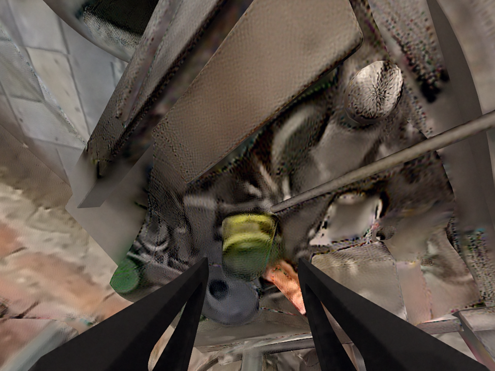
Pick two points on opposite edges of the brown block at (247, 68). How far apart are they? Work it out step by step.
Physical size ≈ 4.0 cm
Edge pixels: (224, 39), (282, 110)
Size in the image = √((282 - 224)² + (110 - 39)²) = 92 px
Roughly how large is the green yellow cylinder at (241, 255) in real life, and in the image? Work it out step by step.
Physical size ≈ 5.4 cm
Edge pixels: (235, 282), (253, 207)
Size in the image = √((253 - 235)² + (282 - 207)²) = 77 px
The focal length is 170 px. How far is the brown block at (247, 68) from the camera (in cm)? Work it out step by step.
Distance = focal length × physical size / size in the image = 170 × 4.0 / 92 = 7.4 cm
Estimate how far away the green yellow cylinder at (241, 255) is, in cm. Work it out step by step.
Distance = focal length × physical size / size in the image = 170 × 5.4 / 77 = 11.9 cm
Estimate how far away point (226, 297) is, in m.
0.146
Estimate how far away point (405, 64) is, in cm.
8.3
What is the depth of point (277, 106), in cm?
8.0
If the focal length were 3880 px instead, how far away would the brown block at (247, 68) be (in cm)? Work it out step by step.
Distance = focal length × physical size / size in the image = 3880 × 4.0 / 92 = 168.7 cm
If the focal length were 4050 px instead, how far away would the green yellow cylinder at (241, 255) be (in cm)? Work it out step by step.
Distance = focal length × physical size / size in the image = 4050 × 5.4 / 77 = 284.0 cm
